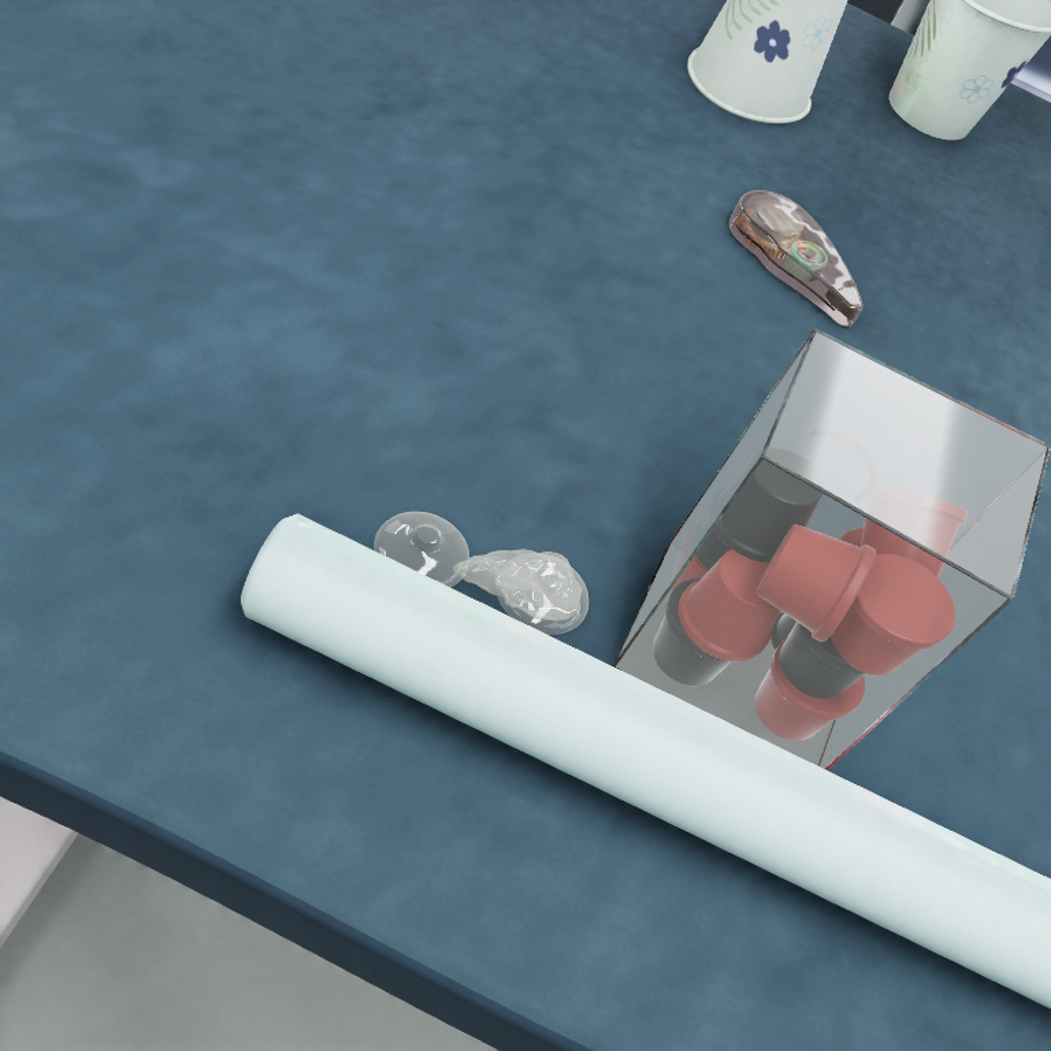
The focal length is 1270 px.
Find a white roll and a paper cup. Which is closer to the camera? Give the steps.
White roll: at (888, 846), depth ≈ 38.8 cm
Paper cup: at (764, 58), depth ≈ 68.7 cm
Comparison: 38.8 < 68.7
Closer: white roll
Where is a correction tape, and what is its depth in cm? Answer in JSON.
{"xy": [760, 222], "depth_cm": 62.1}
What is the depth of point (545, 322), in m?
0.551
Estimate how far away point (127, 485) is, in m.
0.434
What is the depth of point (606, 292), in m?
0.577
